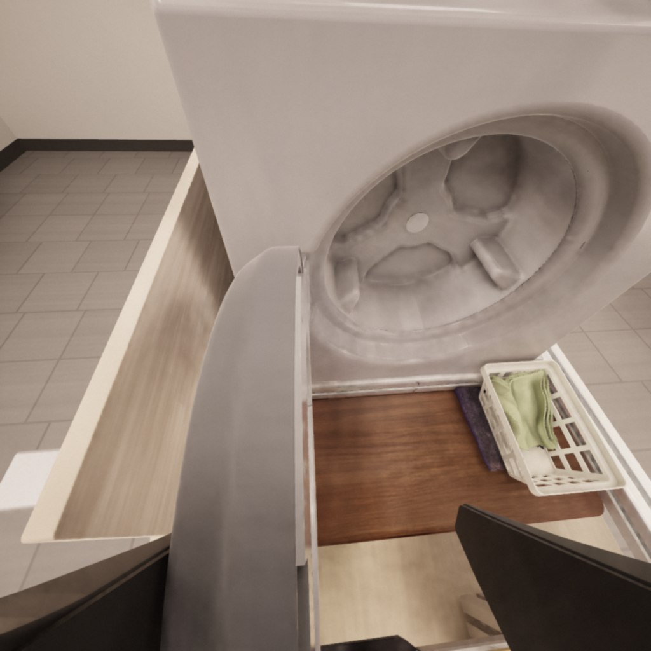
**Estimate the camera's range to the washing machine door @ <257, 571>.**
43 millimeters

**Estimate the distance from the camera to the purple cloth @ <483, 441>.**
360 millimeters

**From the camera, how far is the white basket @ <537, 458>?**
352 millimeters

**How much distance separates the camera from the spot at pixel <518, 570>?**
66 millimeters

